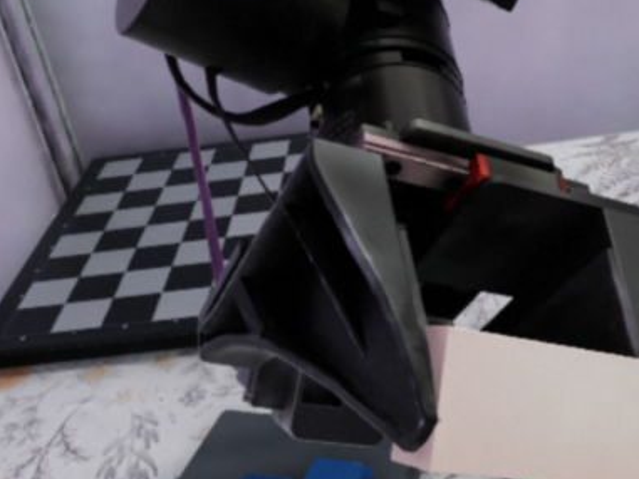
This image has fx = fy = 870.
**Question:** Find the difference in distance from the camera, the spot at (83, 96) versus the spot at (230, 451). Answer in centimeters.
**Answer:** around 37.8 cm

**Question:** the pale pink block located at (592, 434) or the spot at (146, 290) nearer to camera
**Answer:** the pale pink block located at (592, 434)

**Question:** Say the depth of the spot at (71, 41). Answer in centimeters.
**Answer:** around 83.8 cm

**Question:** Is the spot at (366, 466) less than 20 cm out from the lens? Reply YES or NO.
**Answer:** NO

**Question:** I want to know how far the spot at (624, 392) is from the camera. Answer in centimeters.
**Answer:** around 20.4 cm

**Question:** how about the spot at (591, 96), is it farther than 40 cm from the camera
Reply YES or NO.
**Answer:** YES

**Question:** Estimate how far the pale pink block located at (592, 434) lies from the spot at (146, 290) in the physical scene. Answer in centimeters.
**Answer:** around 48.0 cm

